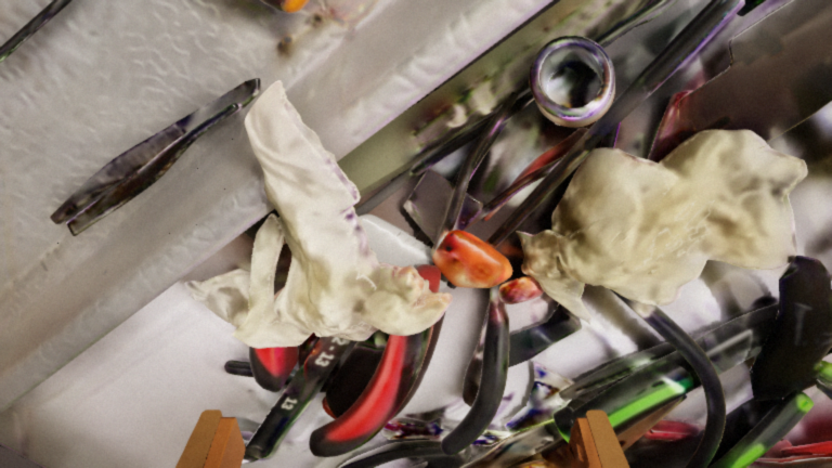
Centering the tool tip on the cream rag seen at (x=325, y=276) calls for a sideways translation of 0.9in to the left.
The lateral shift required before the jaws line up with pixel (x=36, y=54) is 4.1in to the left.
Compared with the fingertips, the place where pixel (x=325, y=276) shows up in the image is higher.
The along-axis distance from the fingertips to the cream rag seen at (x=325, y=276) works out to 1.5in.
